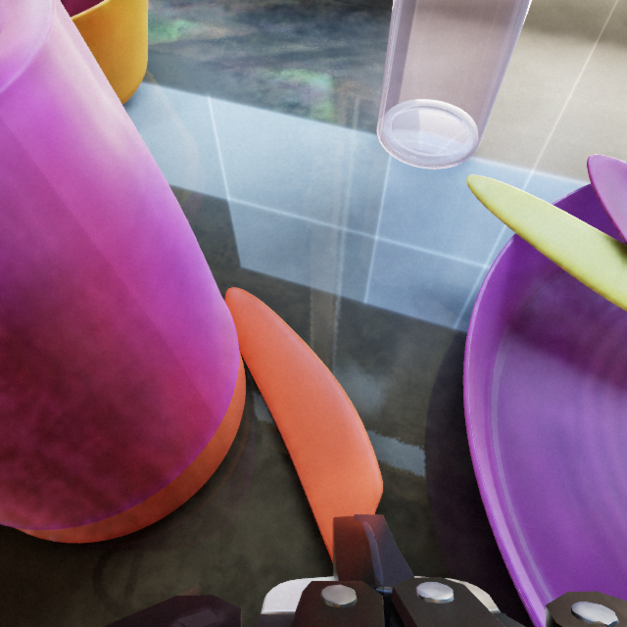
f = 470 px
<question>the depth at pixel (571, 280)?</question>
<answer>Somewhere near 15 centimeters.</answer>
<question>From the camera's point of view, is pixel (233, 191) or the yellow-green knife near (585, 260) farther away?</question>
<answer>Pixel (233, 191) lies farther out.</answer>
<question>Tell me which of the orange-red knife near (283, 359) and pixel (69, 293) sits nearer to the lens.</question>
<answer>Going with pixel (69, 293).</answer>
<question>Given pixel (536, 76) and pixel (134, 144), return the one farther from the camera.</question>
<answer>Pixel (536, 76) lies farther out.</answer>
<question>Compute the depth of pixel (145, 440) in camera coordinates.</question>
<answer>Pixel (145, 440) sits about 9 centimeters away.</answer>
